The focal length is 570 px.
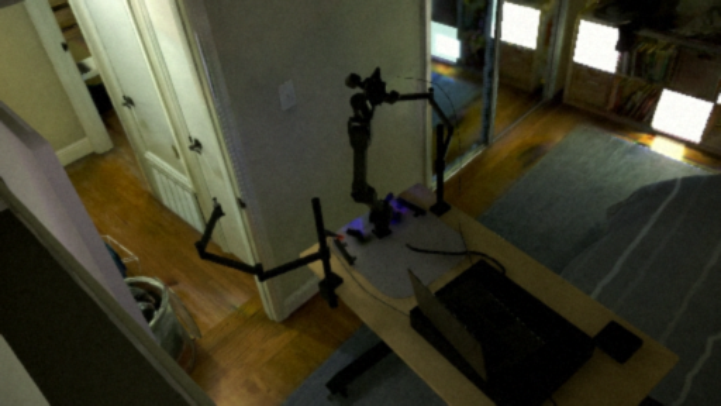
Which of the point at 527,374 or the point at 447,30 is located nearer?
the point at 527,374

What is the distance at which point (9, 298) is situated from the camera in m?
0.733

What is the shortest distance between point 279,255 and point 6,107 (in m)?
1.884

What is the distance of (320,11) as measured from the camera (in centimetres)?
250.3

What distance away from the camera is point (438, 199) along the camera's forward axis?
7.696ft

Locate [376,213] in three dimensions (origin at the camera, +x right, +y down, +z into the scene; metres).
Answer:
(0.064, 0.042, 2.230)

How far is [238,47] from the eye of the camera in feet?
7.426

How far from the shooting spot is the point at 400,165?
3502mm

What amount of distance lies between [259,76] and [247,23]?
23.9cm

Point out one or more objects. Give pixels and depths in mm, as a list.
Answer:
- laptop [465, 308]: 1878 mm
- wall plate [282, 90]: 2524 mm

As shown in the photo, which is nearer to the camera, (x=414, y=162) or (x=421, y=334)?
(x=421, y=334)

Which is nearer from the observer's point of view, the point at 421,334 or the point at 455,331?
the point at 455,331

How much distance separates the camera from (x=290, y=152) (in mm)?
2733

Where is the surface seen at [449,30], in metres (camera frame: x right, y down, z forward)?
(0.537, -1.037, 3.396)

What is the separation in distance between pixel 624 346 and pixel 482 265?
0.518m

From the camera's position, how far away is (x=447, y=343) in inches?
70.90

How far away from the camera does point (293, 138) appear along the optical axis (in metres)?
2.707

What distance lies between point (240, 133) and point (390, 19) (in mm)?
1015
